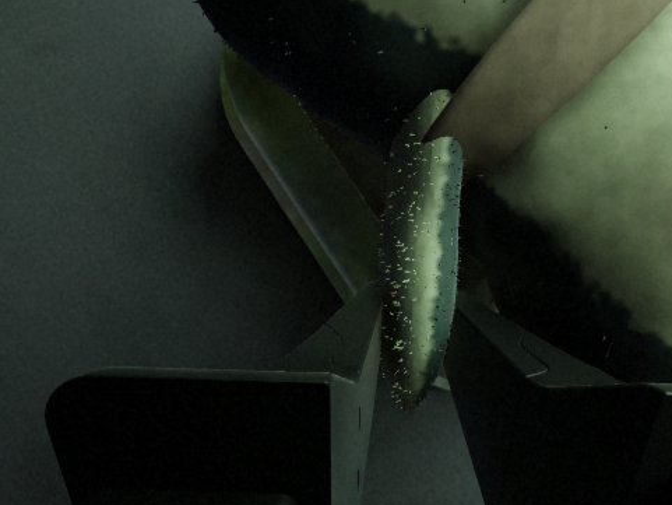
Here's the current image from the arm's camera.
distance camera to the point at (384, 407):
21 cm
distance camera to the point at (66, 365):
23 cm
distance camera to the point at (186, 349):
22 cm
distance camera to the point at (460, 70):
6 cm
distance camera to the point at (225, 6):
8 cm
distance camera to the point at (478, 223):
8 cm
